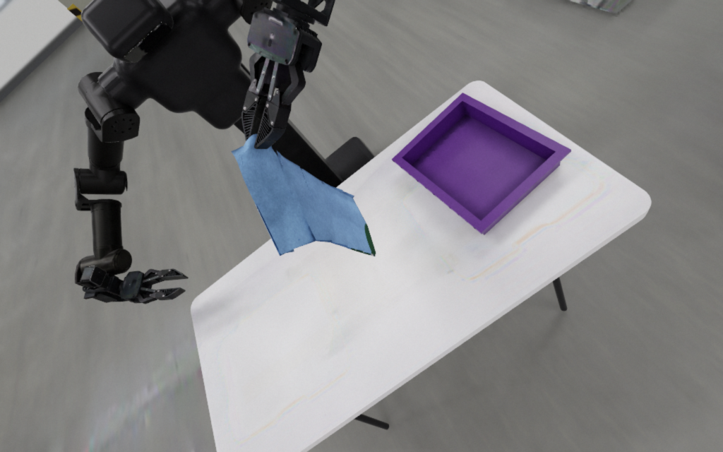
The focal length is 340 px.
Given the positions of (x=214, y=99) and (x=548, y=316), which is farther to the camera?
(x=548, y=316)

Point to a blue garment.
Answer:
(294,214)

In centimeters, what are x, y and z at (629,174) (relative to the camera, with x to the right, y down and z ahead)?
(113.6, -21.7, 146.2)

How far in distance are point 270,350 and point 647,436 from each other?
4.047 ft

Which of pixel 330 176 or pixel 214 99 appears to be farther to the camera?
pixel 330 176

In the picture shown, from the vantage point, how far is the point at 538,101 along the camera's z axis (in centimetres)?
179.7

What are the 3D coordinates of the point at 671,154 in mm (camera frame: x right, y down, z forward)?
(1283, -296, 1426)

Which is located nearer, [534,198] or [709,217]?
[534,198]

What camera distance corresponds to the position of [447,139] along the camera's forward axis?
100.3cm

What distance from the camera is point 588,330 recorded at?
129.6cm

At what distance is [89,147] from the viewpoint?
96.6 cm

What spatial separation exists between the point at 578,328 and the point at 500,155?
2.757 ft

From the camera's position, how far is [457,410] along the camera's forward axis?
1369 millimetres

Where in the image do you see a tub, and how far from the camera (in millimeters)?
[467,174], 928 millimeters

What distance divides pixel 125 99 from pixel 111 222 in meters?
0.407

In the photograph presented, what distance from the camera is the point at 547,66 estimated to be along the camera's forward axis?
1863 mm

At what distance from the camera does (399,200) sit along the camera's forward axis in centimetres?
99.0

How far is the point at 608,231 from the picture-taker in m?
0.731

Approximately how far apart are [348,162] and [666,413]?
1607 millimetres
